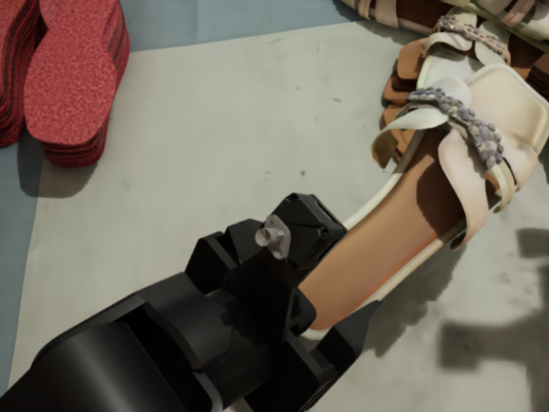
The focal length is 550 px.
**Taking 70 cm as the threshold, is the sandal at pixel <498, 137> beyond it from the camera? Yes or no?**
no

**Can you tell how far the pink insole at pixel <83, 97> is from the camera in cm?**
Somewhere near 52.7 cm.

**How do the spot at pixel <439, 288> and the spot at pixel <386, 47> compare, which is closer to the camera?**
The spot at pixel <439, 288> sits closer.

**How much farther from the viewer is the spot at pixel <323, 317> than the spot at pixel <250, 376> in cm?**
Roughly 7.3 cm farther from the camera.

**how far away is the spot at pixel <513, 224> from the camera in this shot
Use cm.**
The camera is 49.6 cm from the spot at pixel <513, 224>.

**is the spot at pixel <23, 79> nearer to camera compared to the spot at pixel <261, 170>
Yes or no?**
no

